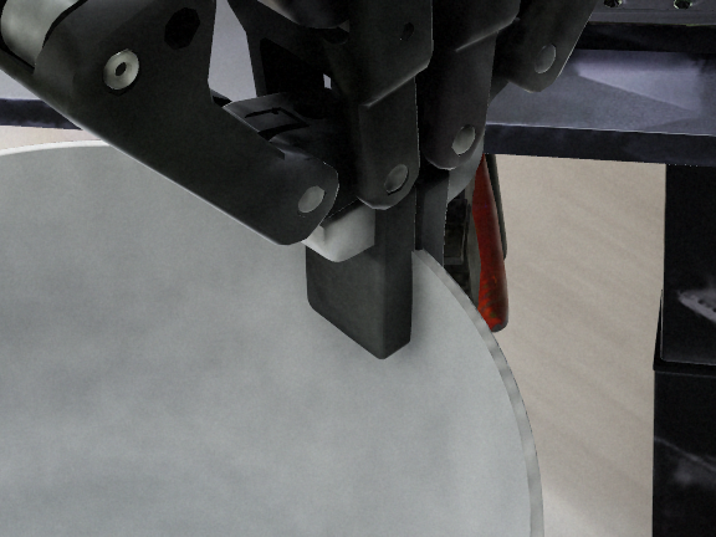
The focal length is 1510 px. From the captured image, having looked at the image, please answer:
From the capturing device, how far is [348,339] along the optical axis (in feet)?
0.936

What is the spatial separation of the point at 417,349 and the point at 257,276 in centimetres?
4.0

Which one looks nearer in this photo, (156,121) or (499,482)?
(156,121)

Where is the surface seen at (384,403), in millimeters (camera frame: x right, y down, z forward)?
(5, 25, 283)

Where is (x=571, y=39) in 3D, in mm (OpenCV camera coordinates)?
(36, -38, 253)

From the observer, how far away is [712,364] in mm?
726

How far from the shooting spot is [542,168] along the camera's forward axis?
1.655 meters

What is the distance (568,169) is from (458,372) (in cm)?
141.2

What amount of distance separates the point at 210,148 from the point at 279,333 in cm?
9.8

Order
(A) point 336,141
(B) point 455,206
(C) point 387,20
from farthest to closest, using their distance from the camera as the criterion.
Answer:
(B) point 455,206 > (A) point 336,141 > (C) point 387,20

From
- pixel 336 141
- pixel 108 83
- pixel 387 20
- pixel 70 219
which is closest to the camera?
pixel 108 83

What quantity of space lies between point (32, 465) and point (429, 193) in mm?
113

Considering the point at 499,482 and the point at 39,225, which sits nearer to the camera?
the point at 499,482

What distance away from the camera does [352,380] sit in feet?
0.946

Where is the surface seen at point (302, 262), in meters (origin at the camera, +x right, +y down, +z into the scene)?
(-0.010, -0.001, 0.284)

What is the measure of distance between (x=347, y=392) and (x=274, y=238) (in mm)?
74

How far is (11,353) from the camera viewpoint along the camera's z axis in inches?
12.15

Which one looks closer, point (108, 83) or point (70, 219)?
point (108, 83)

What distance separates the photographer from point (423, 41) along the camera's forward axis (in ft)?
0.713

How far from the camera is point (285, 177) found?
0.216m

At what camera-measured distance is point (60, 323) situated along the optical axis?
30.8 centimetres

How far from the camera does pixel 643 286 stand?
152.0 centimetres
